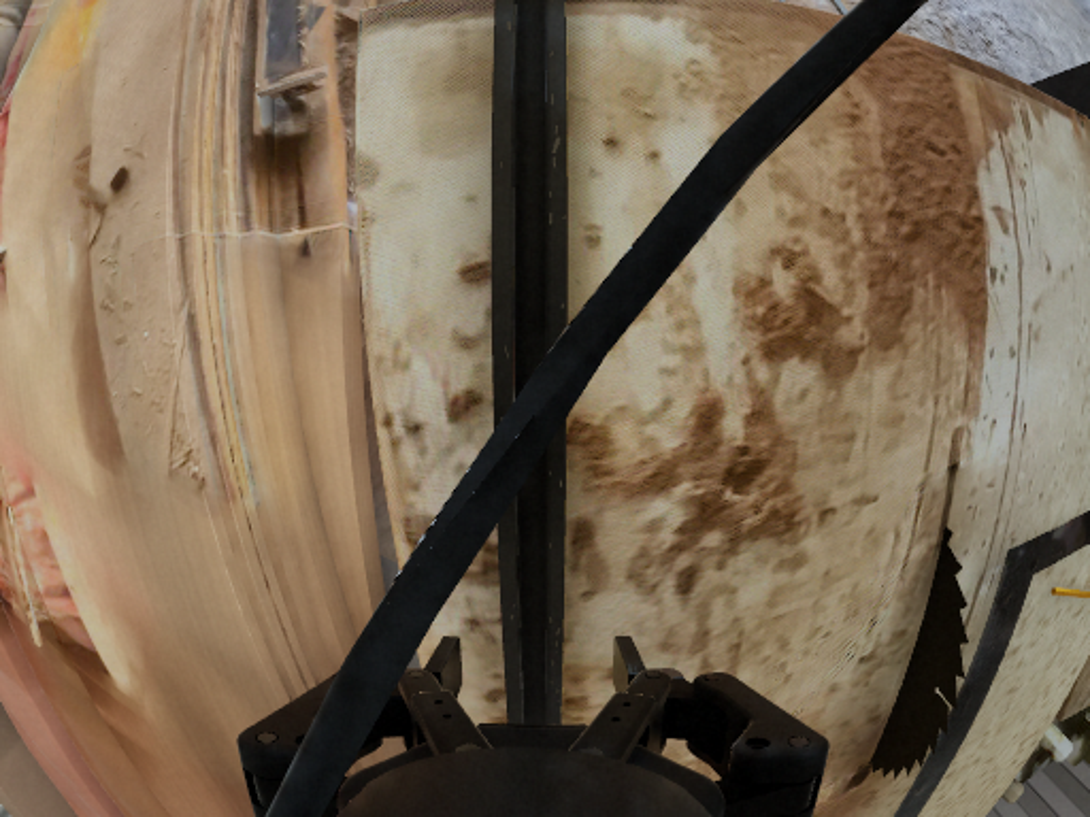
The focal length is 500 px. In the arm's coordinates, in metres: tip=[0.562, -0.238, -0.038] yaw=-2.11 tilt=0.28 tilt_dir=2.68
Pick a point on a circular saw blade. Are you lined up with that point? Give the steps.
Circular saw blade: at (910, 718)
Where the gripper would land: (536, 609)
Gap right in the picture ≈ 0.269 m
Gap up in the picture ≈ -0.130 m
Picture right, in the arm's axes = (cos(yaw), sin(yaw)) = (cos(-2.11), sin(-2.11)) = (-0.513, -0.858)
Picture up, in the arm's axes = (-sin(yaw), cos(yaw)) = (0.858, -0.513)
Move = gap right × picture right + gap up × picture up = 0.269 × (-0.513, -0.858) + (-0.130) × (0.858, -0.513) = (-0.250, -0.164) m
Target = tip + move = (0.562, -0.238) + (-0.250, -0.164) = (0.312, -0.402) m
Length of the move = √((-0.250)² + (-0.164)²) = 0.299 m
Lined up (within 0.02 m)? 0.299 ≥ 0.02, so no
